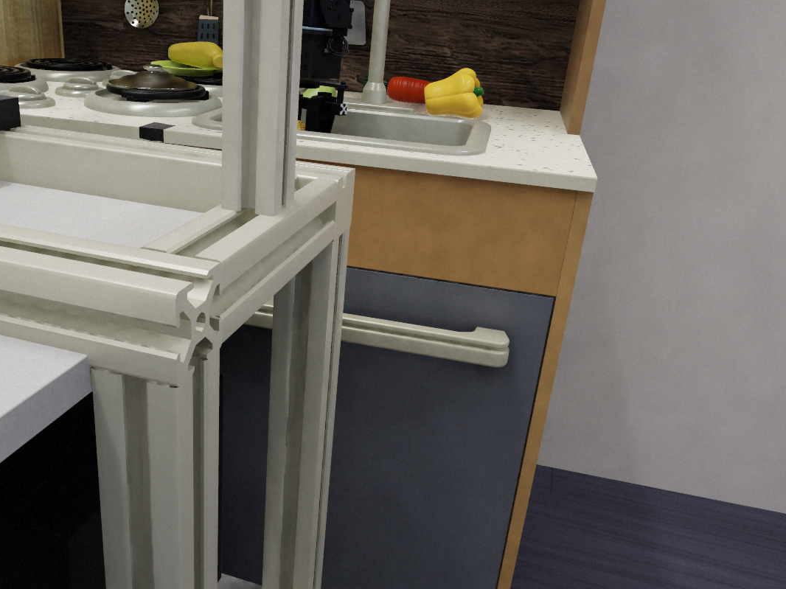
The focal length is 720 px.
longest extent of the yellow bell pepper - 6.4 centimeters
the yellow bell pepper grasp width - 4.4 centimeters
the yellow bell pepper camera range - 77.8 centimeters
more remote of the yellow banana and the silver pot lid - The yellow banana
